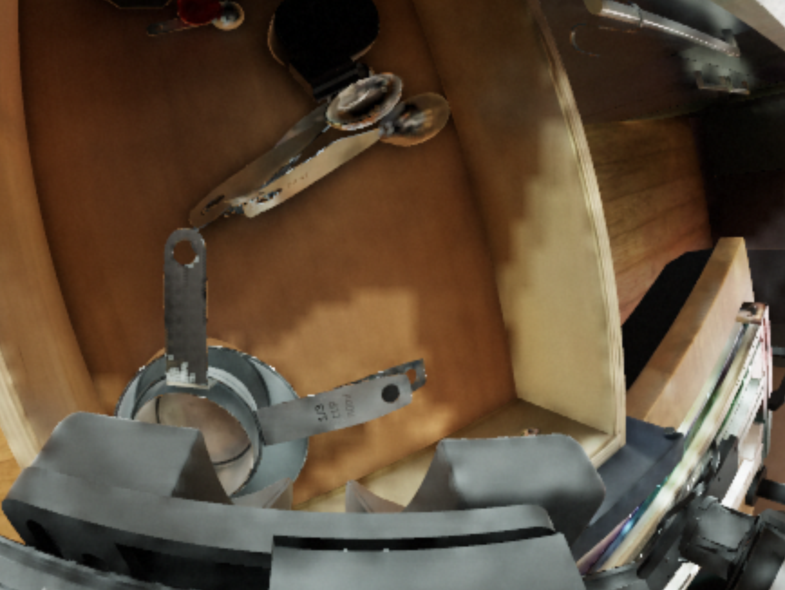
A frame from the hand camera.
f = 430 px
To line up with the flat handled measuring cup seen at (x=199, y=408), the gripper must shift left.
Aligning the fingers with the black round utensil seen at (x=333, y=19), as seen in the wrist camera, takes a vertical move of 179 mm up.
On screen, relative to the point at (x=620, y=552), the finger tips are higher.
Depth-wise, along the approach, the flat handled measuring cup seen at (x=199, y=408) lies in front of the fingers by 47 mm.
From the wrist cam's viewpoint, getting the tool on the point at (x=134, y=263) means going up.
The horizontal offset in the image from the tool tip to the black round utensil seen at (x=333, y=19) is 6 mm to the right.
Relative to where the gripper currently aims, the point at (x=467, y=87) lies 85 mm to the right and 142 mm up.
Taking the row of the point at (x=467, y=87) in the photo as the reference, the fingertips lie below it.
